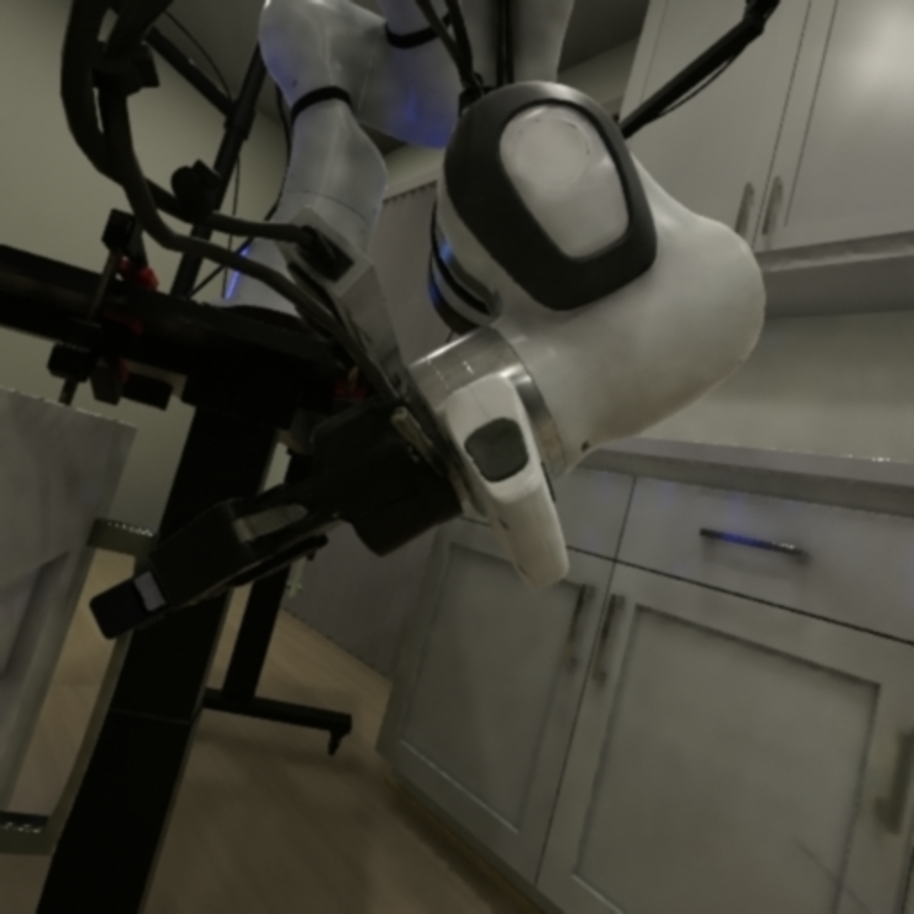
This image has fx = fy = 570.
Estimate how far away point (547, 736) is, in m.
1.072
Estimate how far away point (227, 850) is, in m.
1.033
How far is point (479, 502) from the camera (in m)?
0.266
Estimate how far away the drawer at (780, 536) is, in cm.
88.8
